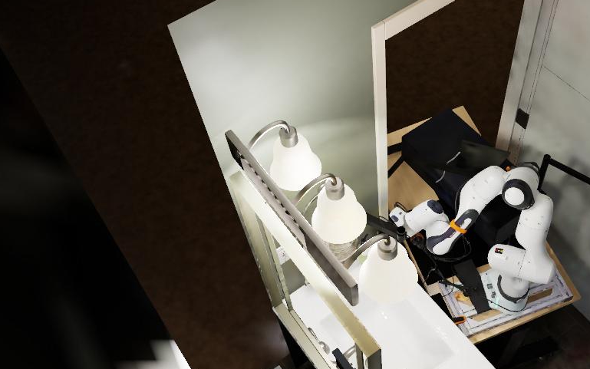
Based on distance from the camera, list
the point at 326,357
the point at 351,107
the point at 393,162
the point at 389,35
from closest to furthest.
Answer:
the point at 389,35 < the point at 351,107 < the point at 326,357 < the point at 393,162

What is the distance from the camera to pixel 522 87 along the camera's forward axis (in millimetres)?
2863

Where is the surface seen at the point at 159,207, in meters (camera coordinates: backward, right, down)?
(-4.244, -0.856, 0.146)

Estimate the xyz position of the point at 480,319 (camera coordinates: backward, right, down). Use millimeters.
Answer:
(-2793, 794, 578)

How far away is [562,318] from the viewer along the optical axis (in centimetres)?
349.4

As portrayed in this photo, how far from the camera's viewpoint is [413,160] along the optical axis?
2.773 meters

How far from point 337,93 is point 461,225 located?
78.3cm

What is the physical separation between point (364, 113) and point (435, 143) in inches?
39.38

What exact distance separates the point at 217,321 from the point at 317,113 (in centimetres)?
201.6

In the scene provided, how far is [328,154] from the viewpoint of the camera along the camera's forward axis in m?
2.263

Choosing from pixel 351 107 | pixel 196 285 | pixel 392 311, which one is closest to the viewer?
pixel 351 107

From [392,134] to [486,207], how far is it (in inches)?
28.03

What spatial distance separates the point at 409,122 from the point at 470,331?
6.378 feet

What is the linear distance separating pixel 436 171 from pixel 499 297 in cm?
65.5

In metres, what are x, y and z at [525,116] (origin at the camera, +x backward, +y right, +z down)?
(-2.955, 1.051, -0.307)

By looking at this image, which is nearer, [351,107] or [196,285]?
[351,107]

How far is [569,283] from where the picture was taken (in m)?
2.824

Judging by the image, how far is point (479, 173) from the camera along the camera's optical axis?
243.5 centimetres

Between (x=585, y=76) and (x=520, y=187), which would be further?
(x=585, y=76)

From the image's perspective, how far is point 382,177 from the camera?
8.391ft

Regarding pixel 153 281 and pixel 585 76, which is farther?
pixel 153 281

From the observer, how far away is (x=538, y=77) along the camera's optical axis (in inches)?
107.82

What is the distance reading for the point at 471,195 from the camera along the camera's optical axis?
96.17 inches
